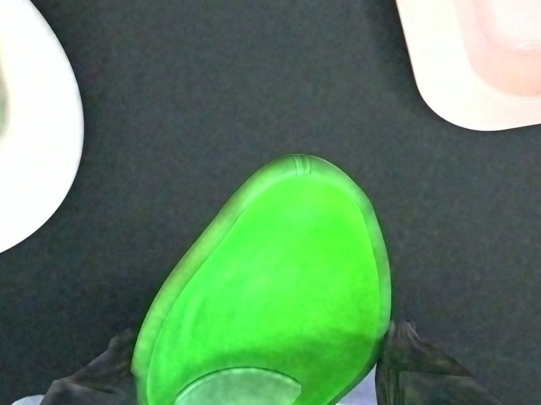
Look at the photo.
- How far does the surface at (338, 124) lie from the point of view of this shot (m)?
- 0.227 meters
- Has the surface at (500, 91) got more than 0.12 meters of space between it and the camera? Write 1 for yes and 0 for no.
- 1
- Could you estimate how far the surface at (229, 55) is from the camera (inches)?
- 8.4 inches
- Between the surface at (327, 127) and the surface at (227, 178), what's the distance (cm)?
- 3.0 centimeters
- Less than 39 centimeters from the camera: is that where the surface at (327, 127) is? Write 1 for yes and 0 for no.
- 1
